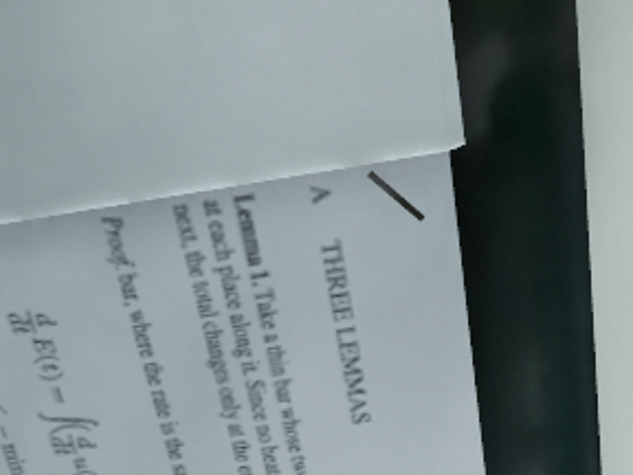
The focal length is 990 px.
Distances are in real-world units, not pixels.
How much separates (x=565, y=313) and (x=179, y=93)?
7.5 centimetres

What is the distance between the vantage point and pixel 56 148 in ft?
0.358

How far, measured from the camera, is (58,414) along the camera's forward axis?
14.8 centimetres

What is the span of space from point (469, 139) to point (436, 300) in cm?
2.3

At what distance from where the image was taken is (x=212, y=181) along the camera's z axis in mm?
111

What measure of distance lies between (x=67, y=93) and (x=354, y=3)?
3.3 cm

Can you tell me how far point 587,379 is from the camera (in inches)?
6.26

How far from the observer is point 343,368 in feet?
0.478

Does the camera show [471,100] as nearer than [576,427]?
Yes

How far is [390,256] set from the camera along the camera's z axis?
13.7 centimetres

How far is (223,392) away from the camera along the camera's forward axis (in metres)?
0.147

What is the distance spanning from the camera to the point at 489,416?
0.162 m

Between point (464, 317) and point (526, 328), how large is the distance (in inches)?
0.63

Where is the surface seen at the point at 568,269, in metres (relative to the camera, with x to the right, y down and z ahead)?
(0.037, 0.005, 0.149)

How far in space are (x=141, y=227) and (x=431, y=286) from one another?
0.041 m

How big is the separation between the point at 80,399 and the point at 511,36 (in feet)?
0.262

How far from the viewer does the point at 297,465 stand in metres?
0.154

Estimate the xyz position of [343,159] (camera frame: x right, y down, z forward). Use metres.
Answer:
(0.003, -0.009, 0.111)

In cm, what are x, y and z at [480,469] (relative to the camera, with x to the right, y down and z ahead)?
(2.5, 3.5, 15.6)
